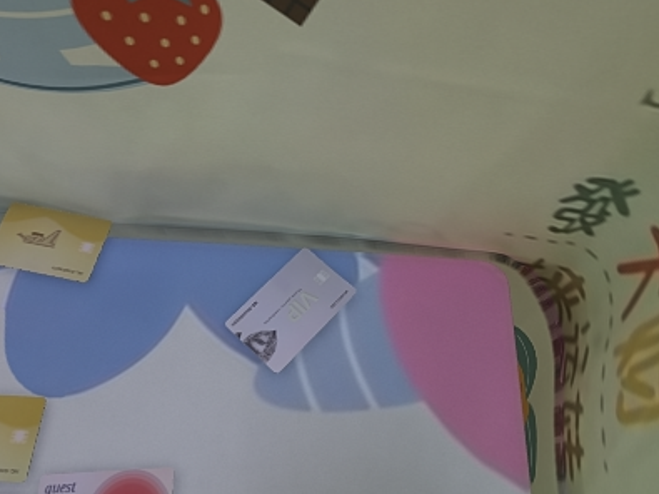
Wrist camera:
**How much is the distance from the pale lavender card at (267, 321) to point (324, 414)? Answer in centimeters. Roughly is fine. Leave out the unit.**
8

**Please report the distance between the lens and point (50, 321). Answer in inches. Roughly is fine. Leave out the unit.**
16

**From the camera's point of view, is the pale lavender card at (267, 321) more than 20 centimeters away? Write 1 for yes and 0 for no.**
1

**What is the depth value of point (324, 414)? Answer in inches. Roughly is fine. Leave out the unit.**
15

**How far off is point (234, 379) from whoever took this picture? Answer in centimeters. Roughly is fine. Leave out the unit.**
38

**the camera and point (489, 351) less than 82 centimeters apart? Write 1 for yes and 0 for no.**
1

